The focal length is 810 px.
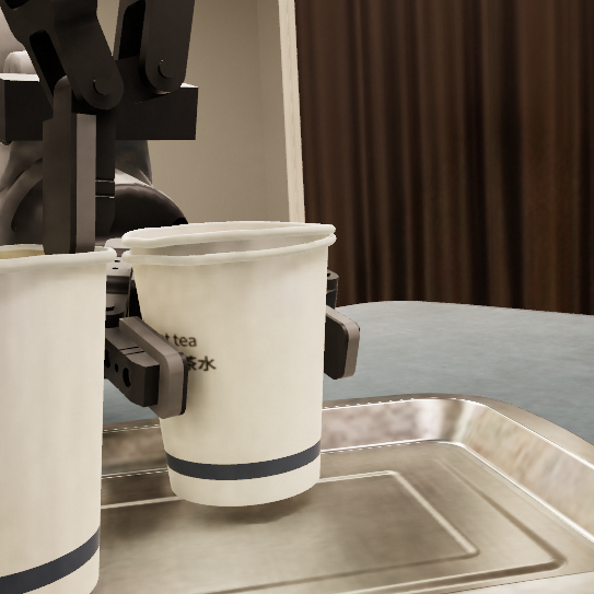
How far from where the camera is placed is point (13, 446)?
0.606ft

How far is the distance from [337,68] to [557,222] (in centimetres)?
35.0

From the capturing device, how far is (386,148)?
3.520ft

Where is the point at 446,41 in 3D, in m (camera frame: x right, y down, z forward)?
(0.191, -0.327, 1.032)

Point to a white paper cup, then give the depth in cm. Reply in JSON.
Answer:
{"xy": [278, 329], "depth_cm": 26.4}

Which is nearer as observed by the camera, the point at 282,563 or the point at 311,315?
the point at 282,563

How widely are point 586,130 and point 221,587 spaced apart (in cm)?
89.2

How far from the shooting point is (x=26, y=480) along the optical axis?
18.8 cm

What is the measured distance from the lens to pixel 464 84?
3.382 ft

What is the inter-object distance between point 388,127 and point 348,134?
0.181ft

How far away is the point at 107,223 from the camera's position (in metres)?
0.217

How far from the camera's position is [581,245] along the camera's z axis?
1008 mm

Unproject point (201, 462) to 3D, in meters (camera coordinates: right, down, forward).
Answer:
(-0.032, 0.055, 0.272)

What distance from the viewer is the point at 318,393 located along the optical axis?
0.286 m

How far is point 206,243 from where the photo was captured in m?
0.254

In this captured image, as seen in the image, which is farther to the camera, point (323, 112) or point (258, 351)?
point (323, 112)

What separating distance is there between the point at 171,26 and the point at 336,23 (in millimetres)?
905
